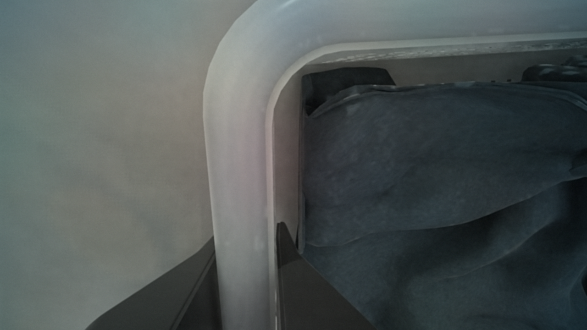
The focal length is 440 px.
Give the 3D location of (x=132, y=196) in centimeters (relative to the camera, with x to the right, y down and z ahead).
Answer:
(-8.1, 1.6, 22.2)

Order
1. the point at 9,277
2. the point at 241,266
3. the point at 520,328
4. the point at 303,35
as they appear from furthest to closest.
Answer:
the point at 520,328 → the point at 9,277 → the point at 241,266 → the point at 303,35

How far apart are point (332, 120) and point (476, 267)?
0.109m

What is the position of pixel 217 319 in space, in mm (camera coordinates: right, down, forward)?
(-23, 48, 136)

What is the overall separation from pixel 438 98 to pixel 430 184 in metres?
0.048

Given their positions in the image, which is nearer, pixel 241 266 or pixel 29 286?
pixel 241 266

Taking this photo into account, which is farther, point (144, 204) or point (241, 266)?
point (144, 204)

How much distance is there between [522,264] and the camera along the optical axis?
0.770 feet

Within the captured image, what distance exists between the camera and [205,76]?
205 millimetres

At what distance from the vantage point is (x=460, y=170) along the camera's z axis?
0.181 metres

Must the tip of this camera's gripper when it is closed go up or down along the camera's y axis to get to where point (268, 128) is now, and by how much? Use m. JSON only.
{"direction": "up", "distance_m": 0.036}

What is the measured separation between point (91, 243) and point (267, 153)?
6.32 inches

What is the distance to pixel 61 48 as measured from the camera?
185 mm

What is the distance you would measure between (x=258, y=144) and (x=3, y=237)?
0.578 ft

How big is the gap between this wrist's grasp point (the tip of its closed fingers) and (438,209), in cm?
8.2

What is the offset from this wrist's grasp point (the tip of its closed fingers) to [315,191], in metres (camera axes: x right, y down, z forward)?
(0.022, -0.015, 0.026)

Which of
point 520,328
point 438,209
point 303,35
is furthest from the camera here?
point 520,328

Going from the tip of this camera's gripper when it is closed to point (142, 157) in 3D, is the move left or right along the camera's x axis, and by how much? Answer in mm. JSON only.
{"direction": "left", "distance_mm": 60}

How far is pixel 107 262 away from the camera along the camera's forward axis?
0.235 meters

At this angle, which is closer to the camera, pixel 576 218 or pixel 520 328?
pixel 576 218

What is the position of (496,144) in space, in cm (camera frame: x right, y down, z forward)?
(7.6, -0.8, 16.5)

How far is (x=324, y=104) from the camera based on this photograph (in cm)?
17.6

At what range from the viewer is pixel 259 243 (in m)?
0.117

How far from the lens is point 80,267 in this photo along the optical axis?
232 millimetres

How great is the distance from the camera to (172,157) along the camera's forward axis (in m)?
0.219

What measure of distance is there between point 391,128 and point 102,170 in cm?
13.7
